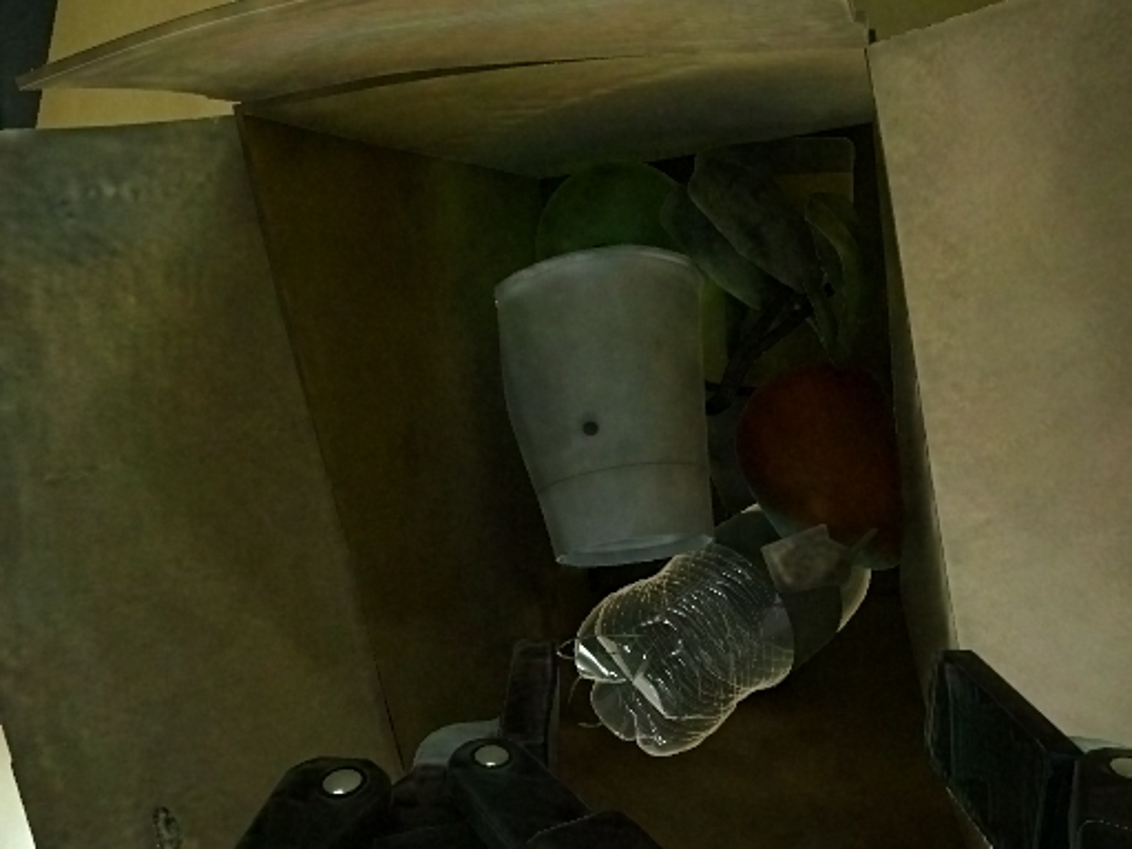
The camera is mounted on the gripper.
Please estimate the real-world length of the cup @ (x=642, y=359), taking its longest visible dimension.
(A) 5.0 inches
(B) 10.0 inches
(A)
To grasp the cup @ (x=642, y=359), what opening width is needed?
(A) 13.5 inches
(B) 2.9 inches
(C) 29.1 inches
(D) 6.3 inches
(B)
